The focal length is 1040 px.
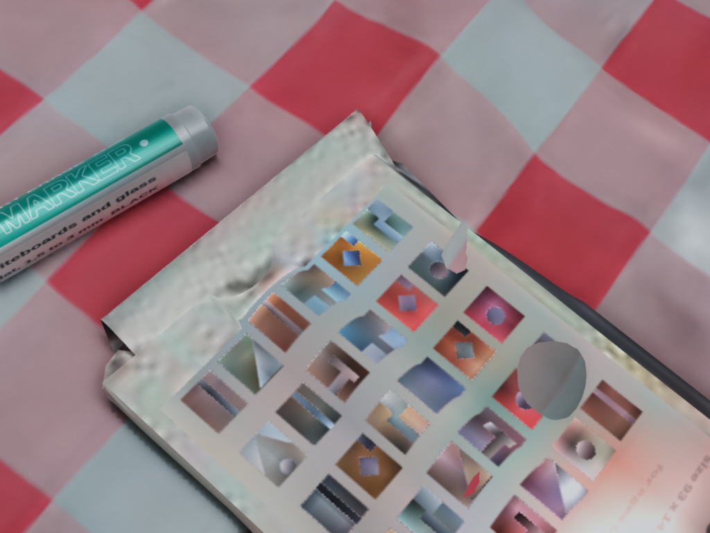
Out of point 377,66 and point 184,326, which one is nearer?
point 184,326

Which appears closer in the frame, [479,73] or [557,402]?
[557,402]

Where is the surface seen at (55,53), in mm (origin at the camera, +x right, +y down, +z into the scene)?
(-86, -61, 300)

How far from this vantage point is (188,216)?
0.916 ft

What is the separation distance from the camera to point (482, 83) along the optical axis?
0.303 metres

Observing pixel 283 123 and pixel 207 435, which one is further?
pixel 283 123

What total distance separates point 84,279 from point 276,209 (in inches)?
2.09

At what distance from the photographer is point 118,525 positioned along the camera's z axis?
24.3 centimetres

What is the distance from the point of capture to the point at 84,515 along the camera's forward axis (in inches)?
9.58

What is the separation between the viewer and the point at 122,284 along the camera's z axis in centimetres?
27.0

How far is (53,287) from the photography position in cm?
26.8

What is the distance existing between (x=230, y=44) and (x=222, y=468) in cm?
13.1

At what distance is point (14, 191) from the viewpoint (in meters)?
0.279

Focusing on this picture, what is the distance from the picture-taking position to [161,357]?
25.2cm

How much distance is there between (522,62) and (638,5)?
50mm

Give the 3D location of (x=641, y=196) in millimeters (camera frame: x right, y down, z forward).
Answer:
(82, -20, 299)

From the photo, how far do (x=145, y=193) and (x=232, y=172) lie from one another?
0.025 metres
